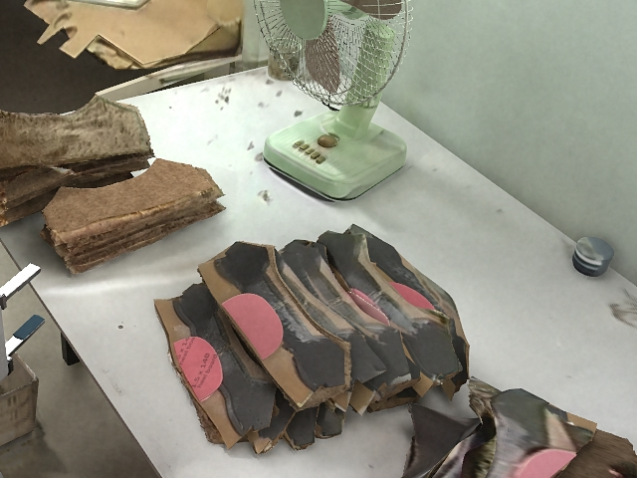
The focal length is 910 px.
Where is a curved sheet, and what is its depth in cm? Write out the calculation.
Position in the image: (523, 431)
Edge pixels: (496, 432), (593, 436)
Size in the image = sqrt((593 - 496)^2 + (436 - 432)^2) = 97 px
True size ≈ 15.1 cm
Depth = focal length * true size / size in the image = 910 * 15.1 / 97 = 141.7 cm
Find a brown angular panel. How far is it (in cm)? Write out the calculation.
Position in the image: (79, 205)
Edge pixels: (45, 221), (199, 173)
Size in the image = sqrt((199 - 45)^2 + (221 - 173)^2) = 161 px
True size ≈ 31.9 cm
Depth = focal length * true size / size in the image = 910 * 31.9 / 161 = 180.3 cm
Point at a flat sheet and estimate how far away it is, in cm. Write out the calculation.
Position in the image: (213, 345)
Edge pixels: (181, 379), (244, 349)
Size in the image = sqrt((244 - 181)^2 + (379 - 349)^2) = 70 px
True size ≈ 11.4 cm
Depth = focal length * true size / size in the image = 910 * 11.4 / 70 = 148.2 cm
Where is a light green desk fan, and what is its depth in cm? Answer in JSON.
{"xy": [343, 141], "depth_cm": 198.9}
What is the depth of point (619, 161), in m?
1.759
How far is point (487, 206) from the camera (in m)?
1.971
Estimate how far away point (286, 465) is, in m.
1.364
